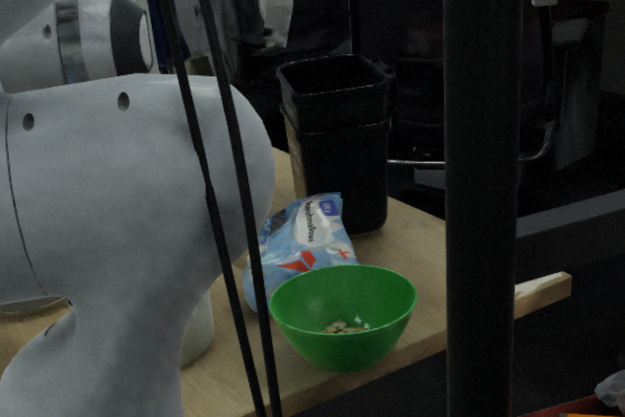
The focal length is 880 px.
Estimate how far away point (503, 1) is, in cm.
35.4
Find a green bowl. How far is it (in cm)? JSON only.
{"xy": [323, 292], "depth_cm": 101.7}
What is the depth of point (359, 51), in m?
2.50
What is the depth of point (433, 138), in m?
2.45
